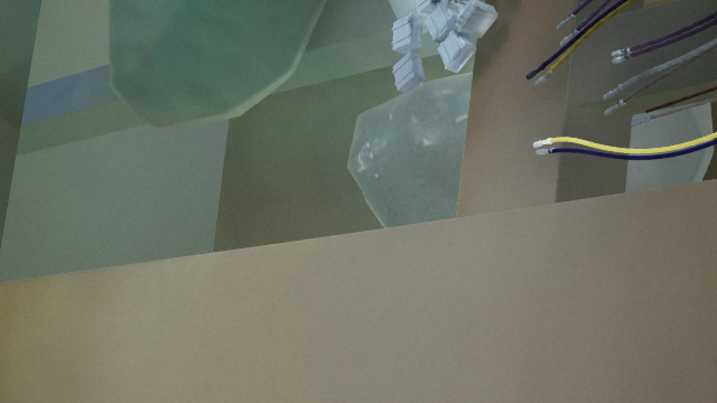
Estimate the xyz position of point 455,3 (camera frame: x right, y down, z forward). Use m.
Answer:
(0.029, -0.060, 0.671)

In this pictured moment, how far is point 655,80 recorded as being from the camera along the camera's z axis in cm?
60.3

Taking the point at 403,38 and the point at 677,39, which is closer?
the point at 677,39

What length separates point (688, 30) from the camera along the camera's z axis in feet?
1.97

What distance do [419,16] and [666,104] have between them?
12.2cm

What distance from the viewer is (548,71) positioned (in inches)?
25.18

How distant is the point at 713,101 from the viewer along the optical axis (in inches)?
23.00

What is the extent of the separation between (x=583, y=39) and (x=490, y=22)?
0.04 meters

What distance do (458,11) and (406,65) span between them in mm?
24

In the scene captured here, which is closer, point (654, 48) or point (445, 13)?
point (654, 48)

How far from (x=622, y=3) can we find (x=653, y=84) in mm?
30

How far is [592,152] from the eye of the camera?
616 millimetres

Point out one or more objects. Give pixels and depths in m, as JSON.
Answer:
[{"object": "loose white housing", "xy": [473, 24], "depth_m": 0.666}]

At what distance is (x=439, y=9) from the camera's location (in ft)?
2.24

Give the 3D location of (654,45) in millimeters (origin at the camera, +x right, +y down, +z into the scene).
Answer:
(81, -43, 607)

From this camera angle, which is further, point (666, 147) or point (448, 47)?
point (448, 47)

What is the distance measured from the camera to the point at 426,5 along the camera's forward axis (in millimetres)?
690

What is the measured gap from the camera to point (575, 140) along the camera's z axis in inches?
24.53
